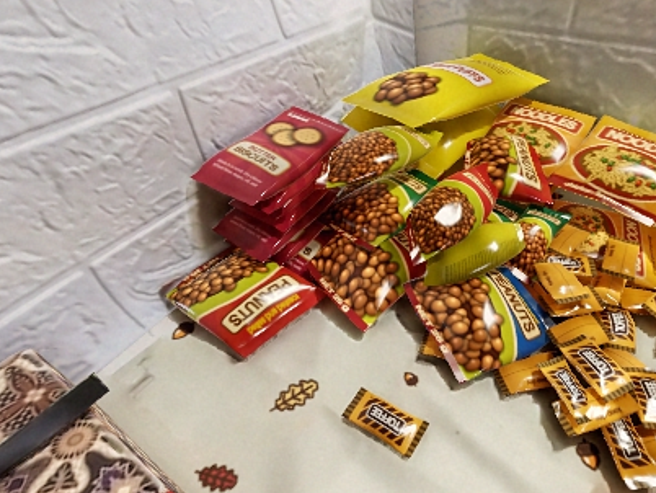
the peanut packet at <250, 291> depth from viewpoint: 351 mm.
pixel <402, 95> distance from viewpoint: 381 mm.
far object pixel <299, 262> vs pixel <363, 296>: Pixel <299, 262>.
